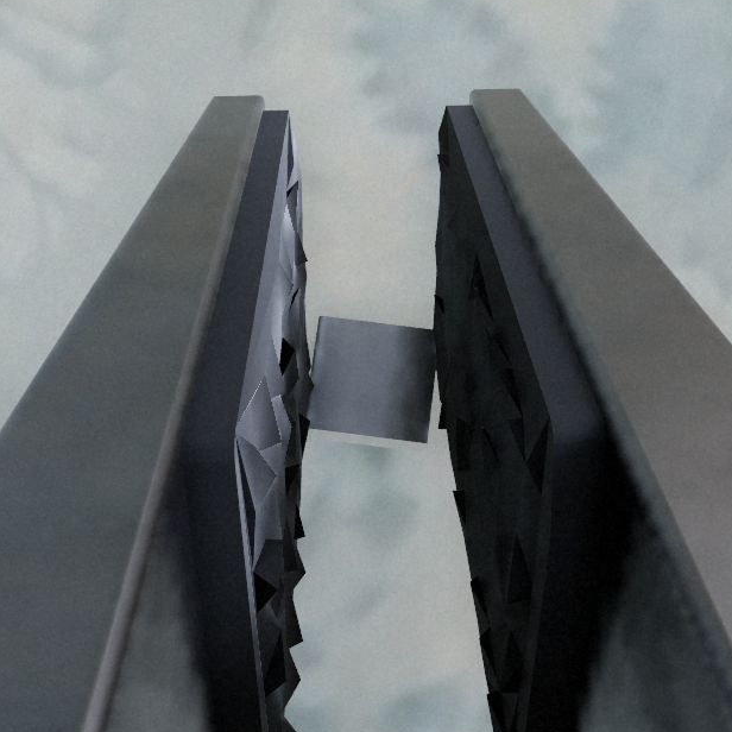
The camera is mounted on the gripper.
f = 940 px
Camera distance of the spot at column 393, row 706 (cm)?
10.8
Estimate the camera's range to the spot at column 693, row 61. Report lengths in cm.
12.8
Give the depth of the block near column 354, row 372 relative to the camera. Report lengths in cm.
7.9
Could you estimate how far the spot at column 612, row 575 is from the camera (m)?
0.035
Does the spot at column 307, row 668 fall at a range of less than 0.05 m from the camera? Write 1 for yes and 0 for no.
0
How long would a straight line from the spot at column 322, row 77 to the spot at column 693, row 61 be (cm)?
5.0
